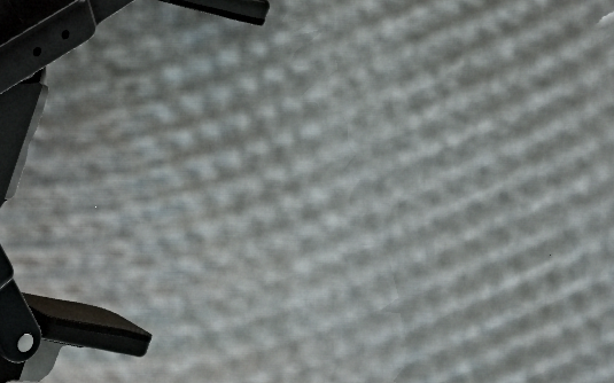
Question: How far apart, point to point, are the surface at (226,52) and the surface at (33,339) (centimetres)? Format: JSON
Answer: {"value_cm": 9.8}

Question: distance from camera to the surface at (226,52) (centimetres)? Format: JSON
Answer: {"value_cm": 89.0}

Question: Depth to the surface at (163,1), please. In centimetres, please. Format: JSON
Answer: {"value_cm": 84.3}

Question: Work out how far the surface at (427,249) is from the camera's viewpoint. In centimetres, please. Format: JSON
Answer: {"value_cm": 92.1}

